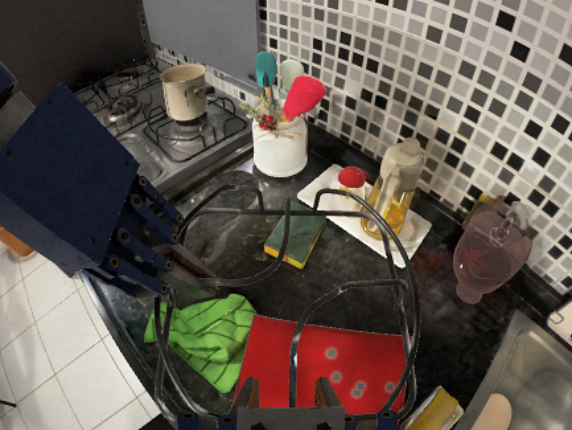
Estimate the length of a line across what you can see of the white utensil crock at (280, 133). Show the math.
Real size ≈ 11.2 cm
Edges: (253, 141), (307, 126)
Size in the image = √((307 - 253)² + (141 - 126)²) = 56 px
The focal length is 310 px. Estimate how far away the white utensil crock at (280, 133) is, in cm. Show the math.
Depth = focal length × real size / size in the image = 310 × 11.2 / 56 = 62.0 cm
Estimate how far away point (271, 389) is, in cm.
31.8
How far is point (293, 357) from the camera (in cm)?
19.8
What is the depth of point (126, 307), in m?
0.460
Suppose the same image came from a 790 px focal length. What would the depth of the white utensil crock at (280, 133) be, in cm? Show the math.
Depth = focal length × real size / size in the image = 790 × 11.2 / 56 = 158.0 cm
